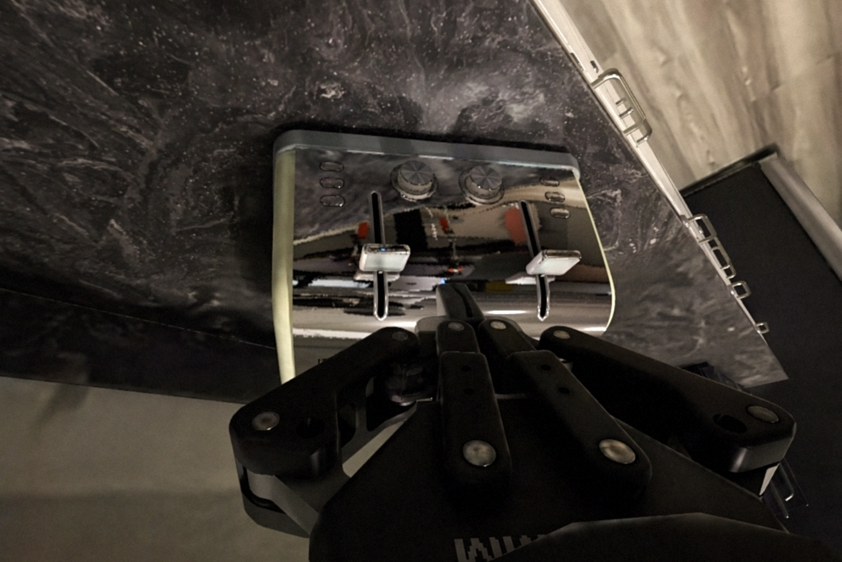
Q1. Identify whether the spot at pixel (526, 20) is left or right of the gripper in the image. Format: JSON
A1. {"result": "right"}

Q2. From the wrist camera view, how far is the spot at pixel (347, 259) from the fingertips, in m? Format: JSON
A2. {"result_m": 0.120}

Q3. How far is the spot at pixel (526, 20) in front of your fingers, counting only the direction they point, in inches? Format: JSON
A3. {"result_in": 6.4}

